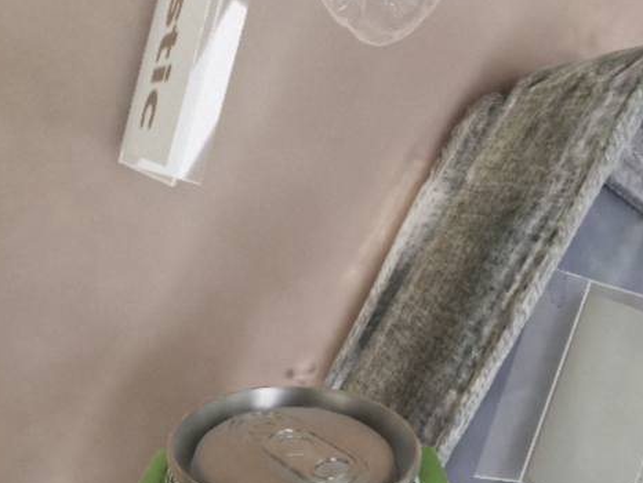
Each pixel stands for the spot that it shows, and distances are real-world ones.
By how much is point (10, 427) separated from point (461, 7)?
0.268 metres

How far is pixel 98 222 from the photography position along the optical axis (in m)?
0.228

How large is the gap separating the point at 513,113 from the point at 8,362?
237 mm

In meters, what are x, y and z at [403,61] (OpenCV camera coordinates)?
(0.037, -0.082, 0.263)

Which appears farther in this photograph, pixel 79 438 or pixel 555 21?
pixel 555 21

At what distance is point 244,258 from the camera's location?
252 mm

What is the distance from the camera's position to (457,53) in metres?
0.272

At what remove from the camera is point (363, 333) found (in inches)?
10.85

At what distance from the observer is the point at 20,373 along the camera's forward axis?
0.745 feet

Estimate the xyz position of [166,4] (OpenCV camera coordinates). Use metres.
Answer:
(-0.056, -0.085, 0.206)

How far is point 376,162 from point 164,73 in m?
0.112

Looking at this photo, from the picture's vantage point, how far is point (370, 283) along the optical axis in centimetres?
27.7

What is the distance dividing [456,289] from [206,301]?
0.106m

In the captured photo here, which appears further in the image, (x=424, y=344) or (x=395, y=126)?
(x=395, y=126)

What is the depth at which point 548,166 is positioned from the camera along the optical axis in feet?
0.717

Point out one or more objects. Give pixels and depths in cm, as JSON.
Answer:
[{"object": "plastic sign", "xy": [184, 72], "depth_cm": 16.8}]

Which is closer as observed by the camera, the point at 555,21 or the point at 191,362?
the point at 191,362

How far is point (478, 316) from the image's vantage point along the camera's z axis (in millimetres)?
213
